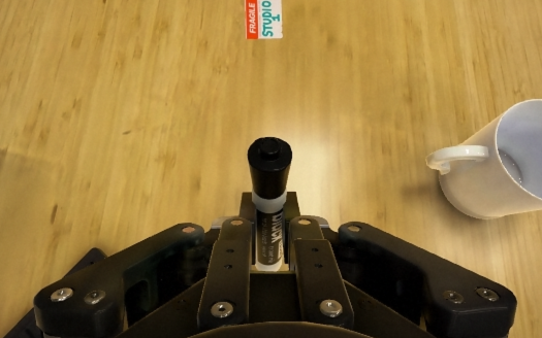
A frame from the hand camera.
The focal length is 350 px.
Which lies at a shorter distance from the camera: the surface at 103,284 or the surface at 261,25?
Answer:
surface at 103,284
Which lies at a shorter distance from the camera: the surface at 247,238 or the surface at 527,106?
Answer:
surface at 247,238
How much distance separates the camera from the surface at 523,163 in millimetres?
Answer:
292
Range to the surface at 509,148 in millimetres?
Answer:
296
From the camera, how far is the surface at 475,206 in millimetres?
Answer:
275
